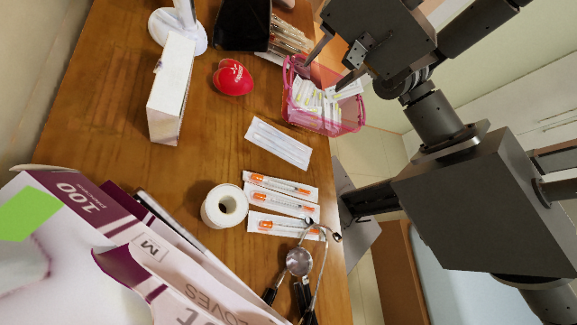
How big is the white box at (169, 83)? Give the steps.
Actual size ≈ 15.3 cm
Edge pixels: (158, 142), (180, 34)
Apparent size = √((180 − 158)² + (142 − 34)²) = 110 px
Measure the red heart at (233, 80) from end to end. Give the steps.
Actual size ≈ 6.2 cm
Edge pixels: (227, 93), (242, 64)
Apparent size = √((242 − 227)² + (93 − 64)²) = 33 px
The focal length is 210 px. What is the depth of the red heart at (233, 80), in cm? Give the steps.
Distance from the camera = focal length × actual size ÷ apparent size = 210 × 6.2 ÷ 33 = 39.5 cm
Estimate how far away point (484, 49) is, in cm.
132.1
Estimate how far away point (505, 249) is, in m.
0.48
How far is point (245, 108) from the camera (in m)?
0.42
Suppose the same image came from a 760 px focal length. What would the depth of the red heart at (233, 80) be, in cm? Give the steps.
Distance from the camera = focal length × actual size ÷ apparent size = 760 × 6.2 ÷ 33 = 142.8 cm
